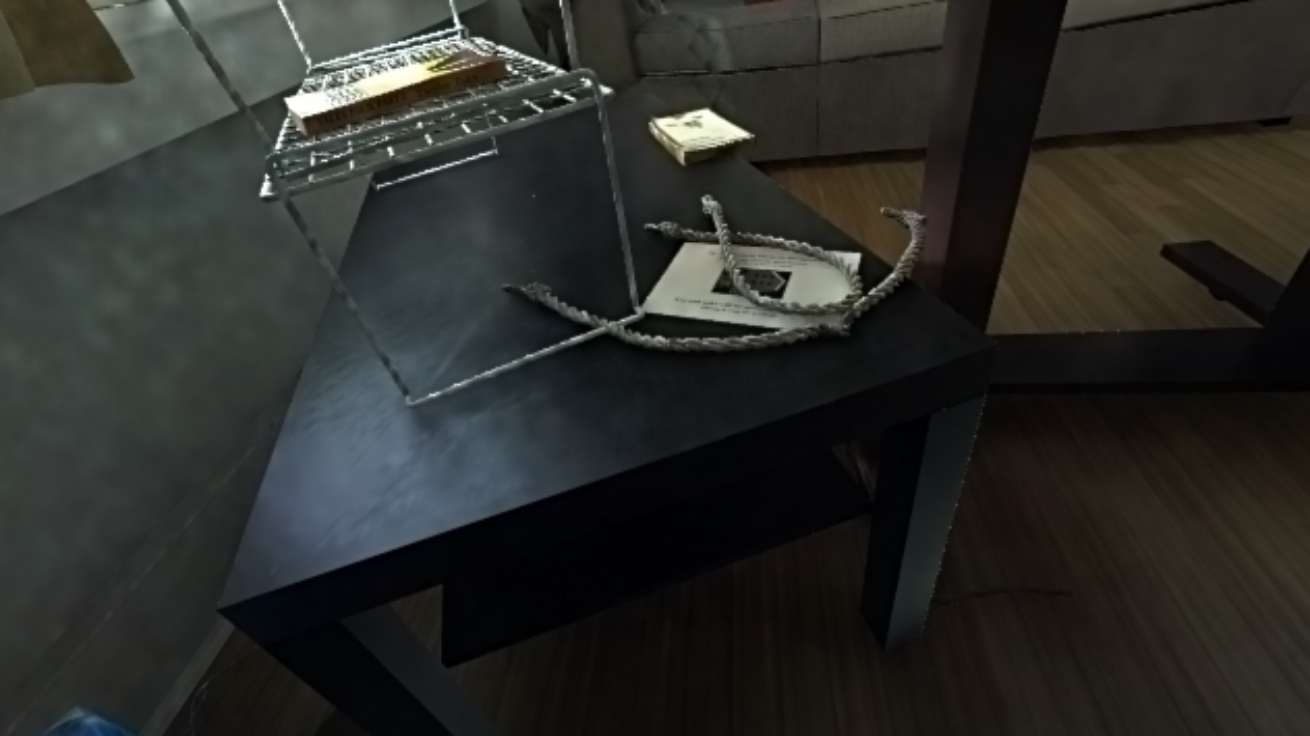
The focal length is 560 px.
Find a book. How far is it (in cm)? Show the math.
Location: (318, 119)
Endpoints: (292, 118), (505, 60)
Apparent size = sqrt((505 - 292)**2 + (118 - 60)**2) = 221 px
Actual size ~ 18.7 cm
Depth = focal length * actual size / apparent size = 560 * 18.7 / 221 = 47.4 cm
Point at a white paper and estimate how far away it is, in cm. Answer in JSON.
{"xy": [712, 291], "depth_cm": 51.6}
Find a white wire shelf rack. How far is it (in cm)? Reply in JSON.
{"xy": [280, 191], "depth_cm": 35.5}
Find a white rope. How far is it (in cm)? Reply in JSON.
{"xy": [910, 218], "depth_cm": 57.4}
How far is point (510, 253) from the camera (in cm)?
65.2
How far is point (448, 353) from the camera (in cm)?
51.2
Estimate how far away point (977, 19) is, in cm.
59.3
